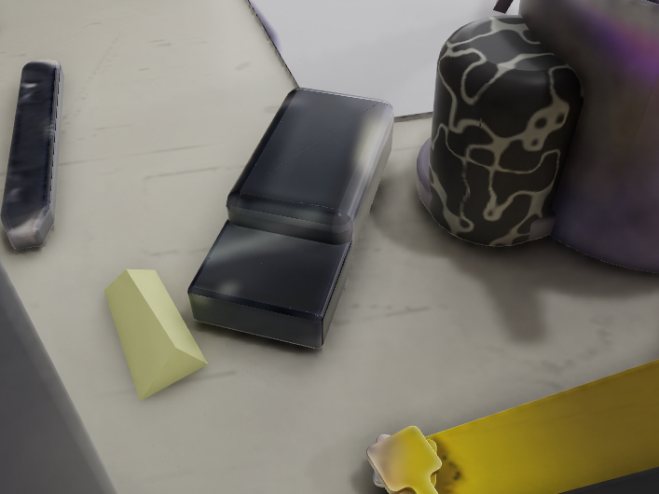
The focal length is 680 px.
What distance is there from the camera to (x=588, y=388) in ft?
0.64

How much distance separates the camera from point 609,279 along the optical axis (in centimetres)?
23.7

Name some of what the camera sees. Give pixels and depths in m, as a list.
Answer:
- small rectangular block (307, 209): 0.224 m
- long slim bar (36, 84): 0.310 m
- small yellow wedge (174, 350): 0.203 m

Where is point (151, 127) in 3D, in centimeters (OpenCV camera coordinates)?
(-7.9, -5.3, 30.2)

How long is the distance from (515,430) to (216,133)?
0.591 ft

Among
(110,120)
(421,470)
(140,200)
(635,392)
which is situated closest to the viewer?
(421,470)

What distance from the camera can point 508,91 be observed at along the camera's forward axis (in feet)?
0.66

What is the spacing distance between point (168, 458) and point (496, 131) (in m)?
0.14

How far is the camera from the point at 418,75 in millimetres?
326

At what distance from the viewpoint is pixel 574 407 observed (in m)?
0.19

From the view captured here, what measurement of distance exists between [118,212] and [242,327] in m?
0.08

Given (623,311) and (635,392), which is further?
(623,311)

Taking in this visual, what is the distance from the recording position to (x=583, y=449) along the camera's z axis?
0.18 metres

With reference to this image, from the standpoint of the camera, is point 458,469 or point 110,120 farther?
point 110,120

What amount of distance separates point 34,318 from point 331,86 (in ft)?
0.55

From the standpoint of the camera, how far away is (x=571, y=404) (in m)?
0.19

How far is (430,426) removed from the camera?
0.20 meters

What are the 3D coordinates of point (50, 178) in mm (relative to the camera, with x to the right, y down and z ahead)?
(-108, -27, 264)
